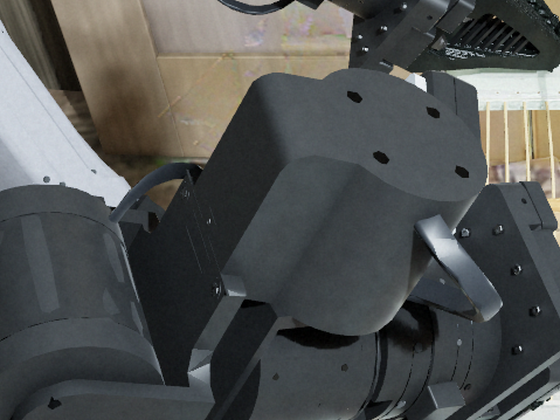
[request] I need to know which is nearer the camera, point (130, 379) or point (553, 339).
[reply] Point (130, 379) is closer.
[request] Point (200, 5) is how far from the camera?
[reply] 1.912 m from the camera.
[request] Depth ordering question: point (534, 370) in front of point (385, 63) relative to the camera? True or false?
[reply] true
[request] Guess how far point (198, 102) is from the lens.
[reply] I'd estimate 2.029 m.
